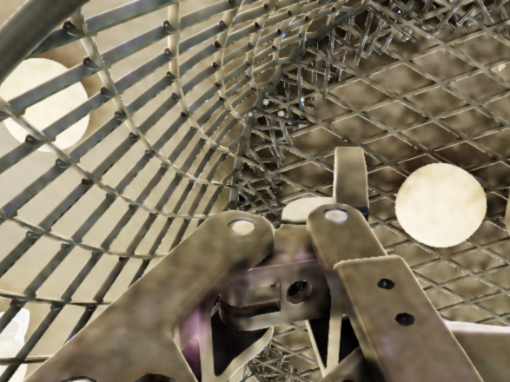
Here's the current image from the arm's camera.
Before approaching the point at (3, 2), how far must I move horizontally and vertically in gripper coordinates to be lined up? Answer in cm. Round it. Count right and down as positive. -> -11, -5
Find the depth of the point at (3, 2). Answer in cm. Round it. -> 16
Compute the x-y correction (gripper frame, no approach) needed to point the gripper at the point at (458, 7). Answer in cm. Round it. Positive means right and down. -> 0, -5
